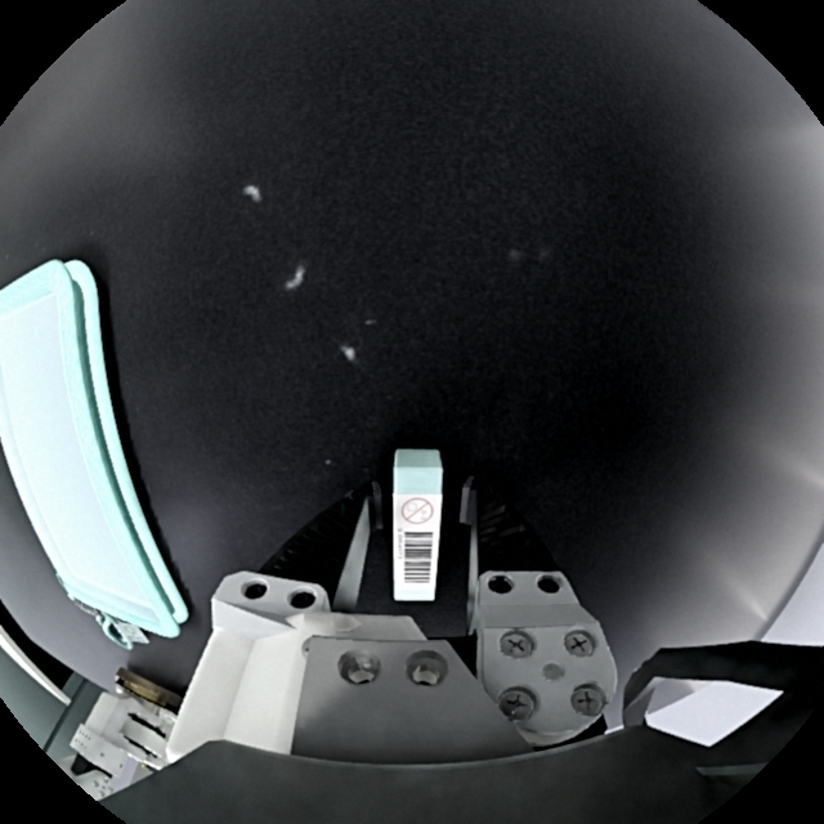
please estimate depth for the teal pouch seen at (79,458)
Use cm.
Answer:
10.2cm, roughly.
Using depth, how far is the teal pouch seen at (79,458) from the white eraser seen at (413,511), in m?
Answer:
Best guess: 0.150m.
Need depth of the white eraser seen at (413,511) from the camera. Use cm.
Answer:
10.7cm, roughly.
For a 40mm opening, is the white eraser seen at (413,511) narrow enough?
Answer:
Yes.
